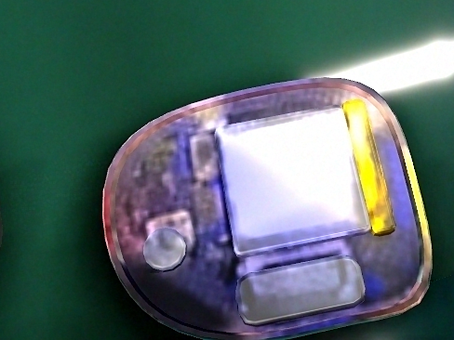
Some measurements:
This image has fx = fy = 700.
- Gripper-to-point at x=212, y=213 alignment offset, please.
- 0.4 centimetres to the left, 0.8 centimetres down.
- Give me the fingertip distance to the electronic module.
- 1.0 centimetres.
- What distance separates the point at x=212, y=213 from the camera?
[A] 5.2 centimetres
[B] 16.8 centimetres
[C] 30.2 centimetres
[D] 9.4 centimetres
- D
